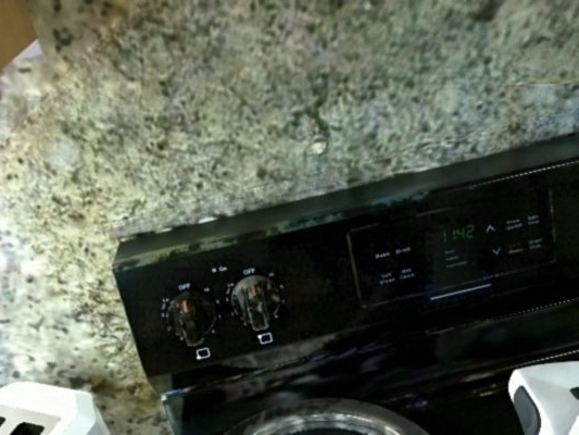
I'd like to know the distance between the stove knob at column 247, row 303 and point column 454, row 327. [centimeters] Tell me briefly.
Just about 27.7 cm.
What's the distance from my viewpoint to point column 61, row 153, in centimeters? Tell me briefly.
61.6 cm or so.
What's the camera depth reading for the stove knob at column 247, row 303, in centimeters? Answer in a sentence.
The camera is 62.7 cm from the stove knob at column 247, row 303.
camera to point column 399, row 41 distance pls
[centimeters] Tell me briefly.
61.7 cm.
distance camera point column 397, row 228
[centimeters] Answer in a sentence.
I'd estimate 64.2 cm.
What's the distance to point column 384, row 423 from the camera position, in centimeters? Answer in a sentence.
It's roughly 65.8 cm from the lens.
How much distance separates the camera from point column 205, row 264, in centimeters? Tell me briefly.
Maybe 62.9 cm.
